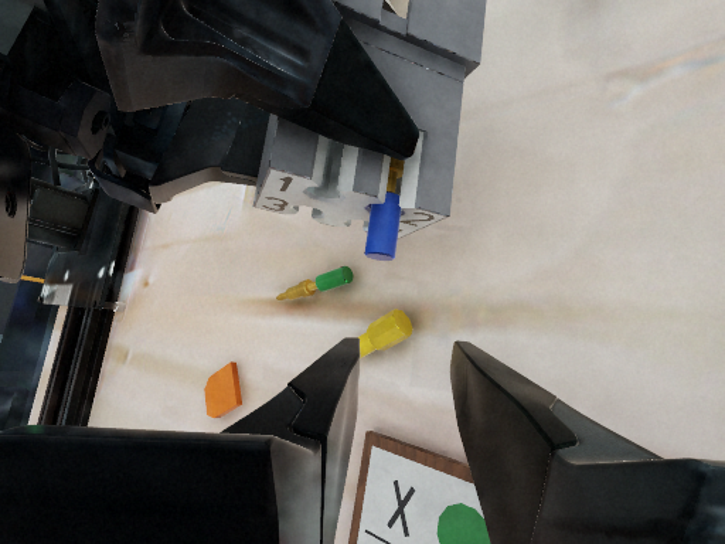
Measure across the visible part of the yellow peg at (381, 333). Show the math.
Actual span ≈ 1.3 cm
Endpoints: (375, 321), (389, 347)
Apparent span = sqrt((389 - 375)^2 + (347 - 321)^2) = 30 px
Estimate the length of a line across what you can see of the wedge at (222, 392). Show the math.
Actual span ≈ 2.9 cm
Endpoints: (219, 369), (225, 415)
Apparent span = sqrt((225 - 219)^2 + (415 - 369)^2) = 46 px
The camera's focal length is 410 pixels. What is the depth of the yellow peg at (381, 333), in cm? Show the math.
Distance = focal length * actual span / apparent span = 410 * 1.3 / 30 = 17.8 cm
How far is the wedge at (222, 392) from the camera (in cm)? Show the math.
Distance = focal length * actual span / apparent span = 410 * 2.9 / 46 = 25.8 cm
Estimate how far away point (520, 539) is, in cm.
6.8
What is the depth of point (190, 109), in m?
0.15
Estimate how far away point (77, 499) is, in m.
0.04
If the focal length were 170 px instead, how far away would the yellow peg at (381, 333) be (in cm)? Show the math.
Distance = focal length * actual span / apparent span = 170 * 1.3 / 30 = 7.4 cm
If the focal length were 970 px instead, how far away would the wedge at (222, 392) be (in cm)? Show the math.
Distance = focal length * actual span / apparent span = 970 * 2.9 / 46 = 61.2 cm
